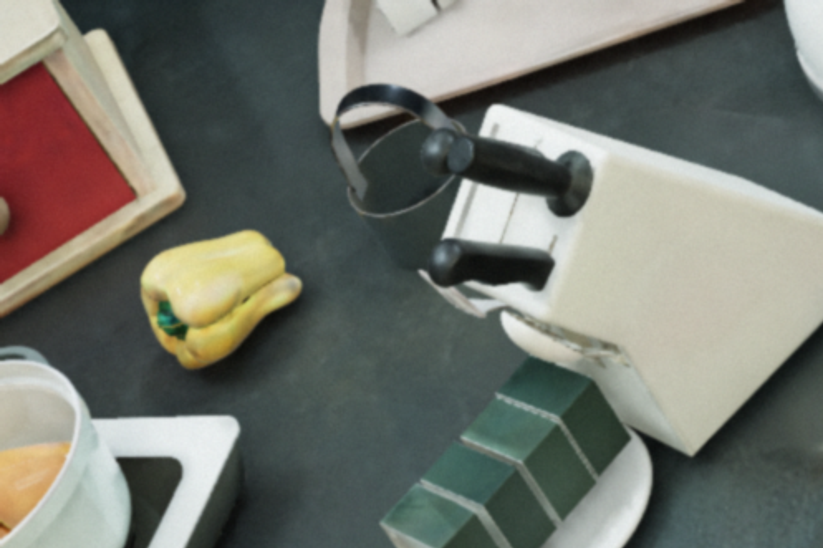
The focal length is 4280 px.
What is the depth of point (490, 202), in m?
1.567
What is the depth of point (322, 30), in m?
1.889
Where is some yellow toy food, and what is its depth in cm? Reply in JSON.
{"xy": [277, 292], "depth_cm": 176.8}
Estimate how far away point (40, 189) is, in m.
1.844
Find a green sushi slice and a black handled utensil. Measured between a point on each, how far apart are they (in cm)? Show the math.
Green sushi slice: at (606, 441), depth ≈ 160.5 cm
Black handled utensil: at (532, 179), depth ≈ 151.6 cm
Gap in the image plane ≈ 9.8 cm
Depth gap = 160.5 - 151.6 = 8.9 cm
Straight-line distance = √(gap in the image plane² + depth gap²) = √(9.8² + 8.9²) = 13.2 cm
